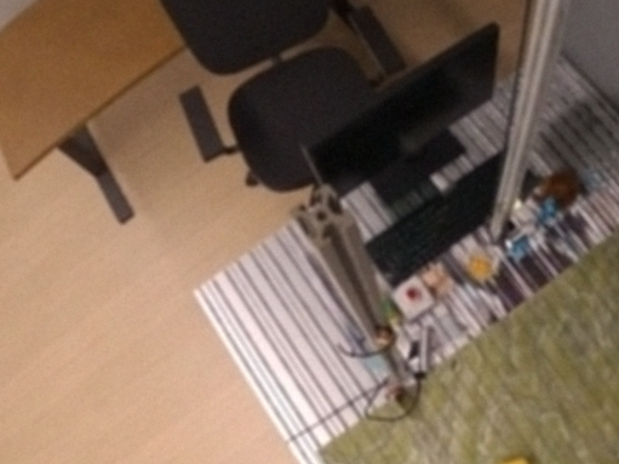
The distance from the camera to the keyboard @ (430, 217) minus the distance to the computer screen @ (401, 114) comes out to 0.2 m.
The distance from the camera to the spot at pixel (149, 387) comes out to 2.3 m.
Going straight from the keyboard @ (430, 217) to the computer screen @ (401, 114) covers 0.3 m.
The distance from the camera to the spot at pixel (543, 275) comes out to 1.4 m.
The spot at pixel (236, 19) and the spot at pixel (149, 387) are 1.4 m apart.
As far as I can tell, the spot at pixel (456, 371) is 1.4 m from the camera.
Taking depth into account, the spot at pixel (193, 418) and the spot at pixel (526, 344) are 1.4 m apart.
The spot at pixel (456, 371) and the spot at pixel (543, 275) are 0.3 m apart.
